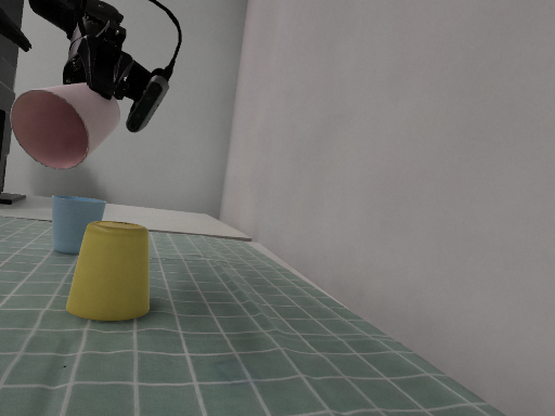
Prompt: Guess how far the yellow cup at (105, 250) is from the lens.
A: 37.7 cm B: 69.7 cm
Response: A: 37.7 cm

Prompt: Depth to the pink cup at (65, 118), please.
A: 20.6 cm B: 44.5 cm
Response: B: 44.5 cm

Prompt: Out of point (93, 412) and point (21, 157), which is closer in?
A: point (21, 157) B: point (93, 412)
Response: B: point (93, 412)

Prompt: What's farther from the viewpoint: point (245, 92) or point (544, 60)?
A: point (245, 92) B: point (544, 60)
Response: A: point (245, 92)

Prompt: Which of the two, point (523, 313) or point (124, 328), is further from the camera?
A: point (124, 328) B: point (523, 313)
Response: A: point (124, 328)

